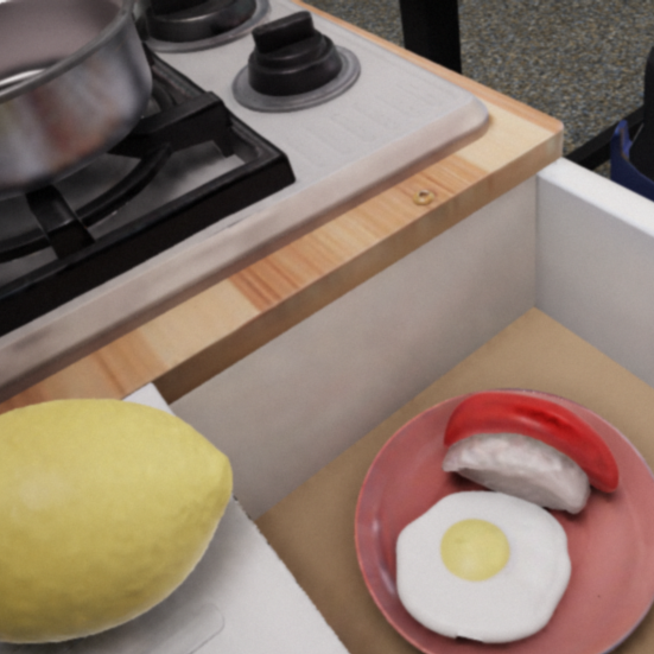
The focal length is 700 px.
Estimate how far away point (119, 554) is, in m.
0.12
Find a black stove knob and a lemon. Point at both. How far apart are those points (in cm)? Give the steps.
Black stove knob: at (311, 59), depth ≈ 25.3 cm
Lemon: at (80, 472), depth ≈ 11.9 cm
Offset in the image plane ≈ 12.5 cm
Depth offset = 25.3 - 11.9 = 13.4 cm
Straight-line distance = √(offset in the image plane² + depth offset²) = √(12.5² + 13.4²) = 18.3 cm
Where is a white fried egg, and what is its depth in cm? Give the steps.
Pixel: (486, 592)
Edge pixels: (396, 567), (570, 567)
Size in the image = 570 - 396 = 174 px
True size ≈ 5.4 cm
Depth = focal length · true size / size in the image = 700 · 5.4 / 174 = 21.7 cm
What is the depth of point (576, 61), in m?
1.33
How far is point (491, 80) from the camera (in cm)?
131.9
